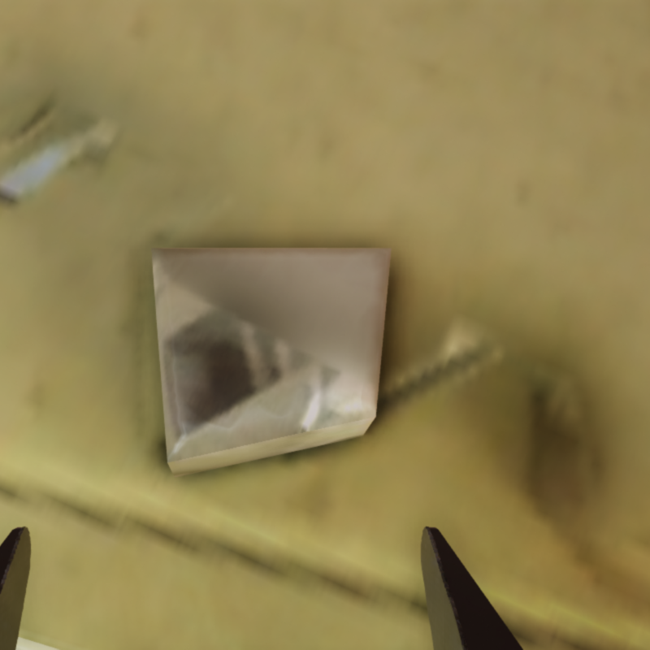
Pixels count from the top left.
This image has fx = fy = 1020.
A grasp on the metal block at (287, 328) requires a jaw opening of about 37 millimetres.
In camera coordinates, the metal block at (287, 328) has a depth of 171 millimetres.
